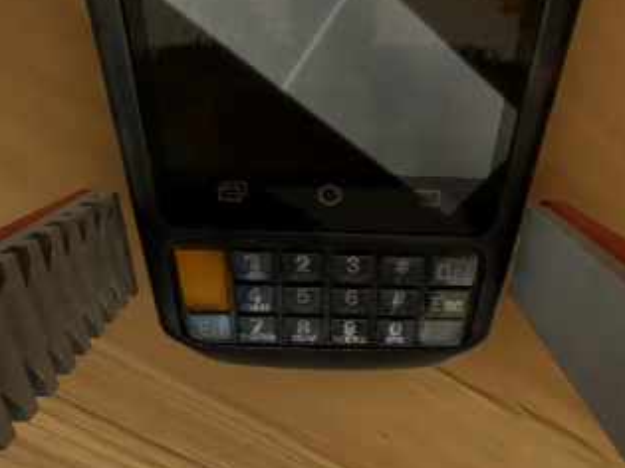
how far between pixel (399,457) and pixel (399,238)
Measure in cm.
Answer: Approximately 9.5 centimeters.
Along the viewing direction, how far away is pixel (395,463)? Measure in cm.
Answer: Approximately 13.3 centimeters.
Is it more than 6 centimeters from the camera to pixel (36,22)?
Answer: Yes.
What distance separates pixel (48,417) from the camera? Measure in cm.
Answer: Approximately 13.2 centimeters.
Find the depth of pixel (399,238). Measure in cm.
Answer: Approximately 7.1 centimeters.
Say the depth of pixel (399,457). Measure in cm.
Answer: Approximately 13.1 centimeters.
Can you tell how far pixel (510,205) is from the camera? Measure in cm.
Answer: Approximately 6.7 centimeters.
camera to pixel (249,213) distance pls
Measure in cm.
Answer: Approximately 7.1 centimeters.
